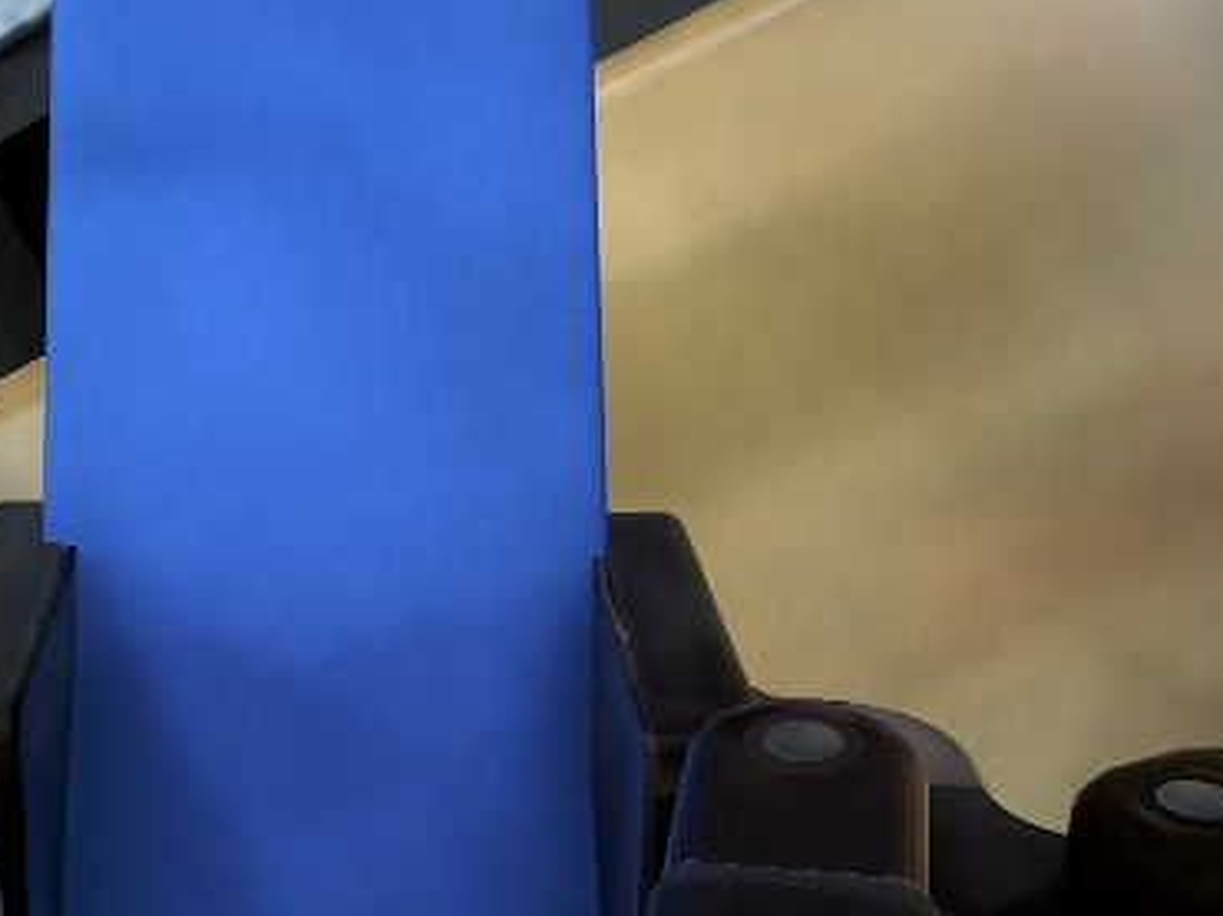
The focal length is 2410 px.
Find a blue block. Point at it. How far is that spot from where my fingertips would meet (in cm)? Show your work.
Where the fingertips would meet: pixel (332, 632), depth ≈ 16.9 cm
Blue block: pixel (418, 176), depth ≈ 15.9 cm
Ahead = object depth - fingertip depth = 15.9 - 16.9 = -1.0 cm
Right of the fingertips ≈ 0.6 cm
Down from the fingertips ≈ -3.1 cm
Distance = √(ahead² + right² + down²) = √((-1.0)² + 0.6² + (-3.1)²) = 3.3 cm
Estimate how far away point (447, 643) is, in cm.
15.4
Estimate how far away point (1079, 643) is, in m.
0.256
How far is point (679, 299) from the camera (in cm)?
26.3
